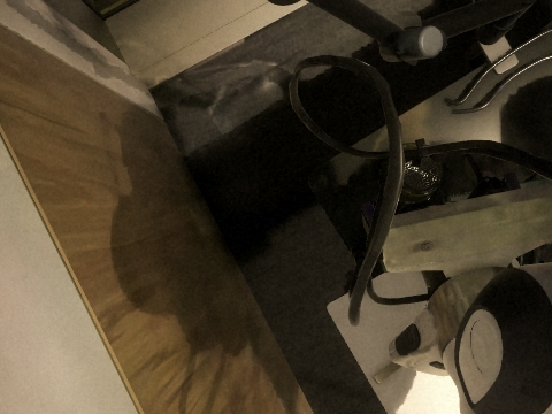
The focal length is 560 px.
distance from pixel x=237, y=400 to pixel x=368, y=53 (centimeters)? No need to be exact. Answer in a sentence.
It's about 91 centimeters.
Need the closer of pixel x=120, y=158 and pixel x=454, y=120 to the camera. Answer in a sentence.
Pixel x=454, y=120 sits closer.
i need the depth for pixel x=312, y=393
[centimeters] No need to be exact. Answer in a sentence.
I'd say 140 centimeters.
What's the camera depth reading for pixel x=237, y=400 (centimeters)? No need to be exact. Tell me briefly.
About 86 centimeters.
